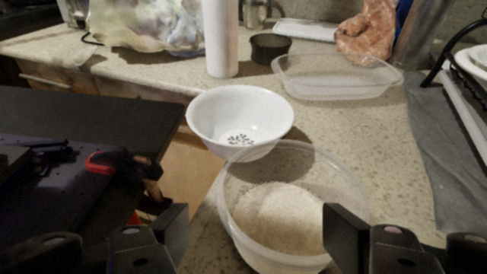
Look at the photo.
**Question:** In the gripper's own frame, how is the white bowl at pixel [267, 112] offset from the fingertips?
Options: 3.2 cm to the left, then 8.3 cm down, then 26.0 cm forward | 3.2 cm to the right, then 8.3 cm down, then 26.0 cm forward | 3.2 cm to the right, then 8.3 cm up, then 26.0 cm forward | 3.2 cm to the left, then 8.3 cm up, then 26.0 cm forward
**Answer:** 3.2 cm to the right, then 8.3 cm up, then 26.0 cm forward

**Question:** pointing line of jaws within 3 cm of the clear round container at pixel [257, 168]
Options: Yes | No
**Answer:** Yes

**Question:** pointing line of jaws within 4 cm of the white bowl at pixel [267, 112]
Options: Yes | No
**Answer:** No

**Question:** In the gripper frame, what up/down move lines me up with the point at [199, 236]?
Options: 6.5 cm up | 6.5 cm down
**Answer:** 6.5 cm down

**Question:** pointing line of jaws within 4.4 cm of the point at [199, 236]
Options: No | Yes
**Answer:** No

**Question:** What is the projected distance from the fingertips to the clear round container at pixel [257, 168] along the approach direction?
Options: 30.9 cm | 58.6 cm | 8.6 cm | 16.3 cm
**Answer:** 16.3 cm

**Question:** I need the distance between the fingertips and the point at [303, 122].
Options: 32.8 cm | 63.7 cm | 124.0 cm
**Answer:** 32.8 cm

